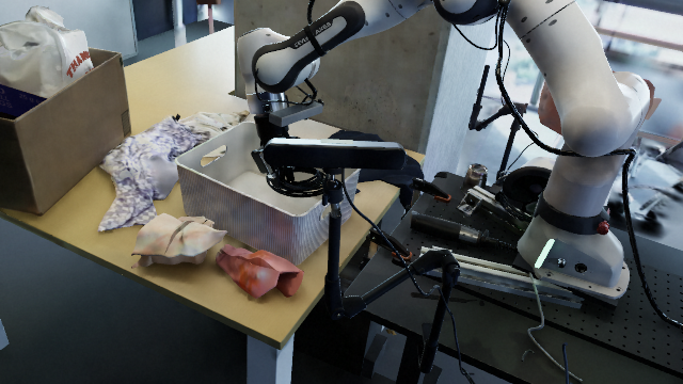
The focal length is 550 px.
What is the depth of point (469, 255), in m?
1.20
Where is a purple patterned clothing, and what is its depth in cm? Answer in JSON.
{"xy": [137, 162], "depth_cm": 150.5}
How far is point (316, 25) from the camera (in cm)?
104.4
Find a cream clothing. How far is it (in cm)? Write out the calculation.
Position in the image: (189, 232)
Endpoints: (135, 241), (224, 236)
Size in the image = √((224 − 135)² + (241 − 236)²) = 89 px
Real size ≈ 19.8 cm
Distance = focal length × real size / size in the image = 550 × 19.8 / 89 = 122.4 cm
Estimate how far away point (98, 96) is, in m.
1.51
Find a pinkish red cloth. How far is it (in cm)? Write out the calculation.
Position in the image: (249, 278)
Endpoints: (217, 252), (296, 291)
Size in the image = √((296 − 217)² + (291 − 252)²) = 88 px
Real size ≈ 20.3 cm
Distance = focal length × real size / size in the image = 550 × 20.3 / 88 = 126.9 cm
